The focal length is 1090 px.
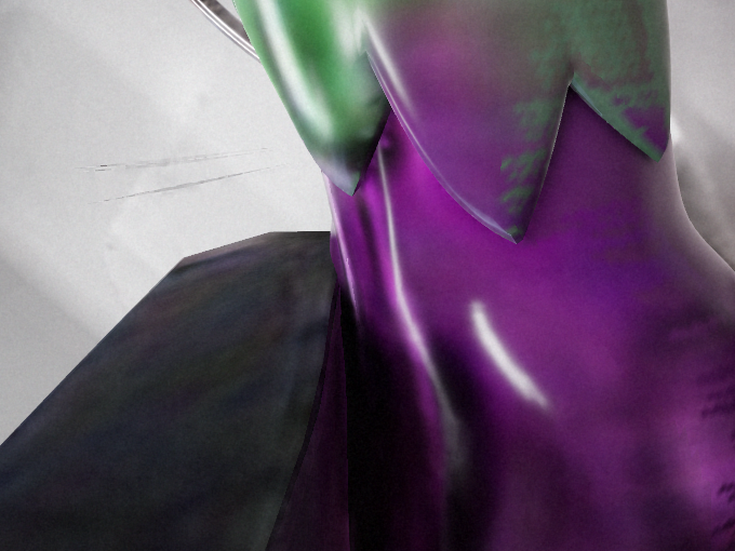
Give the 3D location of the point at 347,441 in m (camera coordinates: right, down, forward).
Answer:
(-0.001, 0.011, 0.077)

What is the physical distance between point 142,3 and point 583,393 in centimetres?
10.9

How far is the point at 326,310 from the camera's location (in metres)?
0.067

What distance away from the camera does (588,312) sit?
0.060m

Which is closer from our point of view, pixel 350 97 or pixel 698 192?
pixel 350 97

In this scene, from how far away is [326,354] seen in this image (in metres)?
0.062

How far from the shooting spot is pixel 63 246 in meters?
0.197

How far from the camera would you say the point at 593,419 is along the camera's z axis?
0.199 ft

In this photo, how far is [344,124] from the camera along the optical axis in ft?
0.180

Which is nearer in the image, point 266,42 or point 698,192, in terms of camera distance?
point 266,42

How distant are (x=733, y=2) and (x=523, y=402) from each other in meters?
0.065

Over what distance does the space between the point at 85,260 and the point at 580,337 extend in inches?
5.90

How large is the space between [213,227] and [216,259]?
10.1cm

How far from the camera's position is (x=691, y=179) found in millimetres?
124

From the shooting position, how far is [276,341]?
0.063 metres

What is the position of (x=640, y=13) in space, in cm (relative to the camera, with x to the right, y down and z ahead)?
(1.5, -1.4, 5.8)
